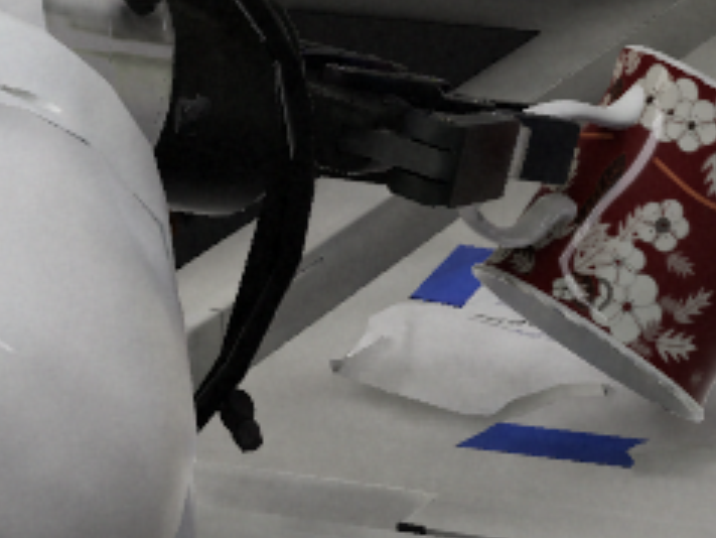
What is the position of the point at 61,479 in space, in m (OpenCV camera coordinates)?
(-0.057, 0.041, 0.881)

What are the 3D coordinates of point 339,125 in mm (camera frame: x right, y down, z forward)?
(-6, -44, 1412)

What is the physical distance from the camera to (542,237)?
1515 millimetres

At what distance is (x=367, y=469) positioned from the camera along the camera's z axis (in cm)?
157.7

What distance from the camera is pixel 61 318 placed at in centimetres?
89.0

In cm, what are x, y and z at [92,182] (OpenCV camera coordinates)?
(-5.6, -1.8, 96.1)

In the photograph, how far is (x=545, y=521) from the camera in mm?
1523

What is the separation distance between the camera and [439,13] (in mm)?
2028

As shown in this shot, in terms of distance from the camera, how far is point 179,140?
138.3 cm

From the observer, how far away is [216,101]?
4.544ft

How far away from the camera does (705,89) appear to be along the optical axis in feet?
4.96

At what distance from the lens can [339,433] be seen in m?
1.61
